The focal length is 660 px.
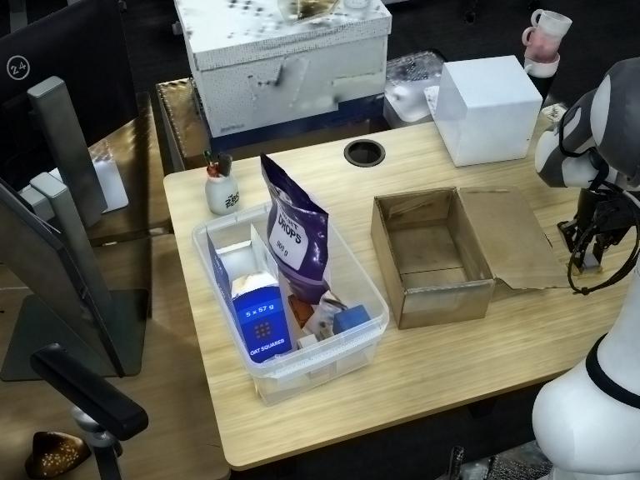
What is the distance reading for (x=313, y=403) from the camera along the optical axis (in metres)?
1.08

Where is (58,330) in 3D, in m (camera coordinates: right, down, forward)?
(-0.523, 0.181, 1.327)

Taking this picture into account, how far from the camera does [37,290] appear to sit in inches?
45.15

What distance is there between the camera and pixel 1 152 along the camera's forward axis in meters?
1.32

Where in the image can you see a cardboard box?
[435,252]

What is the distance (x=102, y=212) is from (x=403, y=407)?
2.689 ft

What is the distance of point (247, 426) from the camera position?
3.470ft

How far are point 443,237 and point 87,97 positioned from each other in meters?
0.81

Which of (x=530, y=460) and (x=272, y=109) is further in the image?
(x=272, y=109)

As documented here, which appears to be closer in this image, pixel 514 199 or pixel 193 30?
pixel 514 199

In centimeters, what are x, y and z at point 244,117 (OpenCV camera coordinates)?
(-19.5, -31.5, 171.1)

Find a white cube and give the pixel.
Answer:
(487,113)

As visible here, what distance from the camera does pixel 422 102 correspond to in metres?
2.12

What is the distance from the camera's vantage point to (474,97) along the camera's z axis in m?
1.36

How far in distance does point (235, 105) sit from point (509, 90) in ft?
2.23

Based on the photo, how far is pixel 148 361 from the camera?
4.235 ft

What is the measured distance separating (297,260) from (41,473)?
0.57 m

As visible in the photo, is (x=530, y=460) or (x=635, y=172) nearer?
(x=635, y=172)

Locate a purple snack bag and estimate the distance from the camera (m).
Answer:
[291,228], 1.096 m

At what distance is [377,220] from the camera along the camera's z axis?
1.24m

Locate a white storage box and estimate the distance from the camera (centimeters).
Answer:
(222,93), 163.9 centimeters
